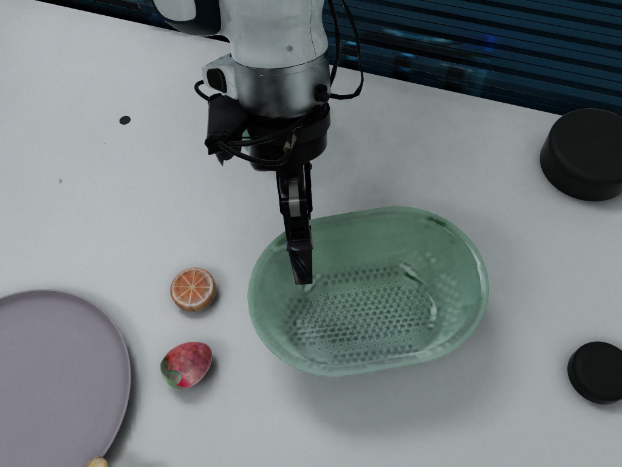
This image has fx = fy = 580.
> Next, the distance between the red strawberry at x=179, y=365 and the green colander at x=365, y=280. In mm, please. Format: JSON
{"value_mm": 248}
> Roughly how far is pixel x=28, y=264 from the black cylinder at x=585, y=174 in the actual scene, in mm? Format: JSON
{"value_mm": 739}
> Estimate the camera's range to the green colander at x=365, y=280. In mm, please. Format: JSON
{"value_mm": 736}
